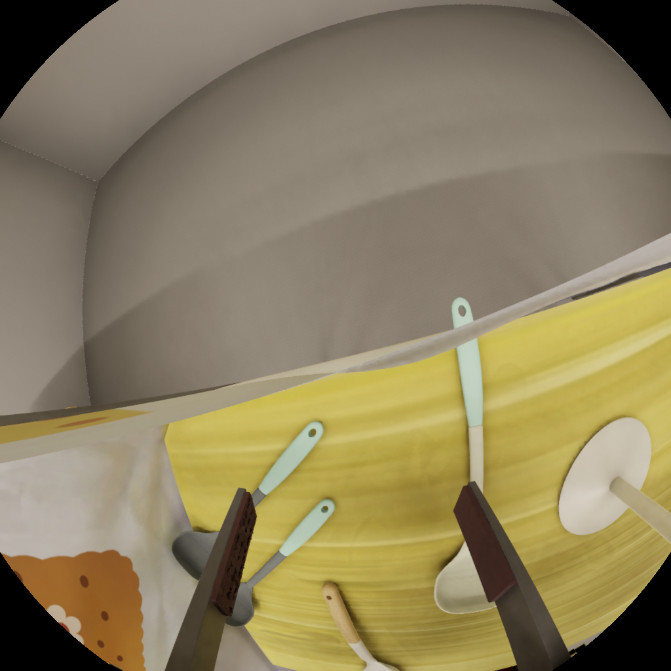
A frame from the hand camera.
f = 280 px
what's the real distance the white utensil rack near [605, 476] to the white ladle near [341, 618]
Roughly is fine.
~14 in

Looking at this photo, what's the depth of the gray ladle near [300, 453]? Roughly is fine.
Roughly 10 in.

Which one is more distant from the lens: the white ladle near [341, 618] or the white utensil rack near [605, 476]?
The white ladle is farther.

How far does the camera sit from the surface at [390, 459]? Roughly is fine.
9 in or so.

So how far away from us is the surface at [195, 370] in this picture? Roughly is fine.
I'd estimate 48 in.

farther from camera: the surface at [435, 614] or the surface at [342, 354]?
That's the surface at [342, 354].

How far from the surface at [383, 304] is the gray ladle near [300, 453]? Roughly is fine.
I get 31 in.

